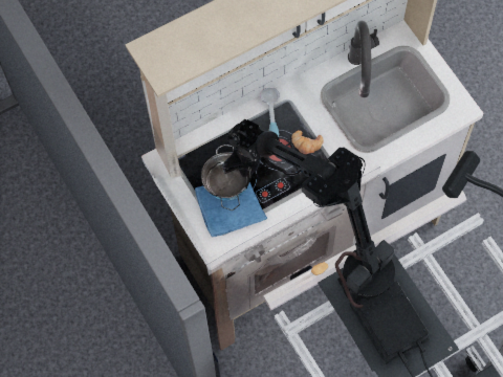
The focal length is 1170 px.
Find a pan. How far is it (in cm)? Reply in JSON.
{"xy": [213, 180], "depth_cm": 231.7}
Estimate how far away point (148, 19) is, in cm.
323.1
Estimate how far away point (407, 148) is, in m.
2.41
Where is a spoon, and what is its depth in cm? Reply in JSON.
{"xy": [272, 97], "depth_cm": 243.4}
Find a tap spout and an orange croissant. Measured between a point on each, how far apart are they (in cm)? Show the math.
Tap spout: pixel (364, 37), depth ≈ 228.6 cm
Orange croissant: pixel (303, 141), depth ≈ 237.0 cm
Offset across the image ≈ 23.6 cm
Depth offset = 237.0 - 228.6 = 8.4 cm
Distance = √(offset across the image² + depth offset²) = √(23.6² + 8.4²) = 25.1 cm
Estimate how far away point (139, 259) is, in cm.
213.0
